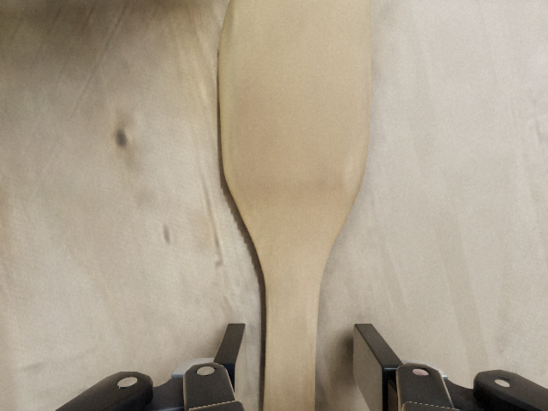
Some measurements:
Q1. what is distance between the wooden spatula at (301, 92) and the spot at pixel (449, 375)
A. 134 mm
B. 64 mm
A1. A. 134 mm

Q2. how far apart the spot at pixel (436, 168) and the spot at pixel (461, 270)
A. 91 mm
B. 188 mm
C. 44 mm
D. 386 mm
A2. C. 44 mm

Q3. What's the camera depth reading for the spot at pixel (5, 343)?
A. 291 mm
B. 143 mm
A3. B. 143 mm

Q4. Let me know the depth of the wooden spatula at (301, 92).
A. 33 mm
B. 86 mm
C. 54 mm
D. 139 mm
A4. D. 139 mm

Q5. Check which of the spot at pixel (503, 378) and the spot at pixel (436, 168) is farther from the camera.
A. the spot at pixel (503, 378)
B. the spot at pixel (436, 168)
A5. B. the spot at pixel (436, 168)

